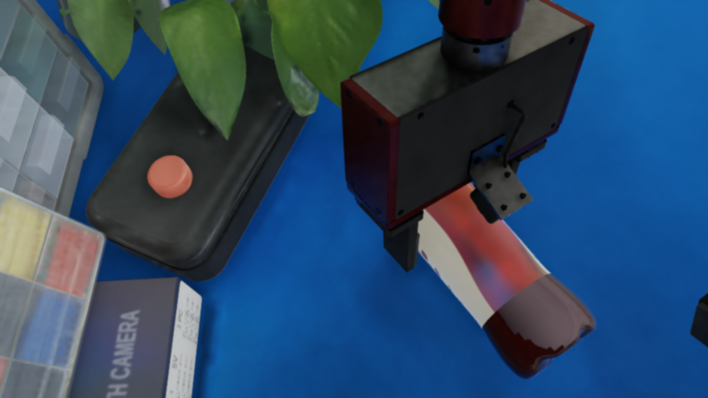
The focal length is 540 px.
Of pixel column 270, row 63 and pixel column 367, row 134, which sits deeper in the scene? pixel column 270, row 63
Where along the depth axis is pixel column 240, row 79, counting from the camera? roughly 15.7 inches
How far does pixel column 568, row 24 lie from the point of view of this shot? roughly 12.4 inches
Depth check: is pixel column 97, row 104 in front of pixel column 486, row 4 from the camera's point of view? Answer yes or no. no
